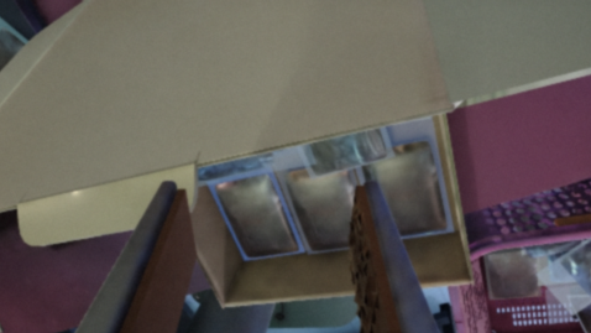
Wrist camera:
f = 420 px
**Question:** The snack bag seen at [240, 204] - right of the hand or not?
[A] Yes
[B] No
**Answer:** B

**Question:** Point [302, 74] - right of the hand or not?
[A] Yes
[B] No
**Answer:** A

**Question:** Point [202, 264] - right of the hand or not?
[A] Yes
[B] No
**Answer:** B

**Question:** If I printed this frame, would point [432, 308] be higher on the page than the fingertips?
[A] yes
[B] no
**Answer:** B

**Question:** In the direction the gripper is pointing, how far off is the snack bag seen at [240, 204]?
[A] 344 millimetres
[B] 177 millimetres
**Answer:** A

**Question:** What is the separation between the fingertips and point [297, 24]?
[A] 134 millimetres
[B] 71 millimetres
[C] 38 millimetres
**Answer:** A

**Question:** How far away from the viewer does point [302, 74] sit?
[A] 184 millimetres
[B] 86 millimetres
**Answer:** A

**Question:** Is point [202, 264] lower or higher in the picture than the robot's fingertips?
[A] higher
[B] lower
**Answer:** B

